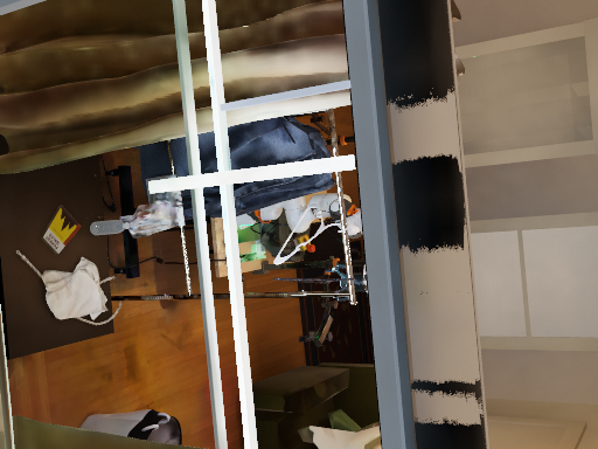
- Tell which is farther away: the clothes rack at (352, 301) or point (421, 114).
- The clothes rack at (352, 301).
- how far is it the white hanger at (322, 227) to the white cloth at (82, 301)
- Roughly 1.10 meters.
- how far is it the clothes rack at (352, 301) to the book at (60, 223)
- Roughly 1.28 meters.
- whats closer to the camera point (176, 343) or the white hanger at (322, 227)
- The white hanger at (322, 227).
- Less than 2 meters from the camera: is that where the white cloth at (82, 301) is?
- No.
